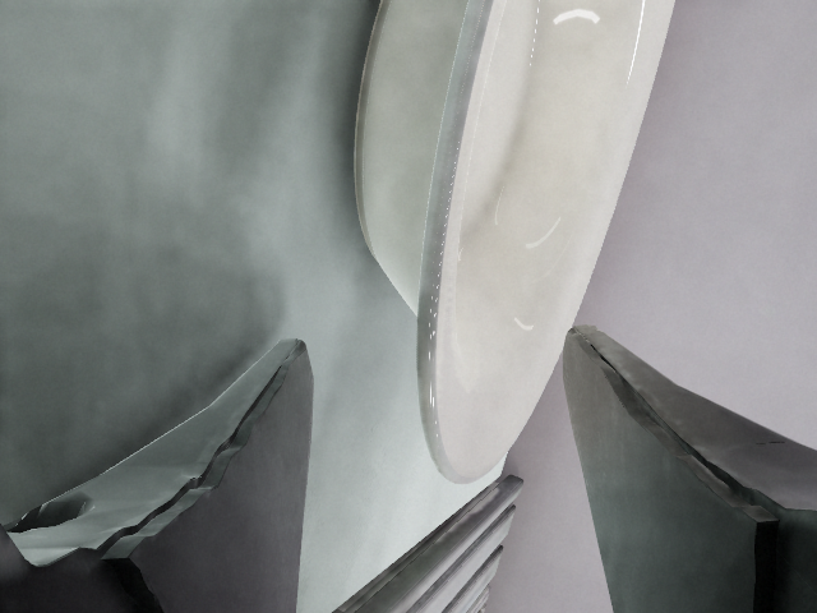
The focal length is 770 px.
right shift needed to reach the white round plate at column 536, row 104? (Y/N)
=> Y
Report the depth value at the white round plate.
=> 24.2 centimetres
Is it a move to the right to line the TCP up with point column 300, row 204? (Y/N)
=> N
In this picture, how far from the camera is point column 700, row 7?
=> 47.4 centimetres
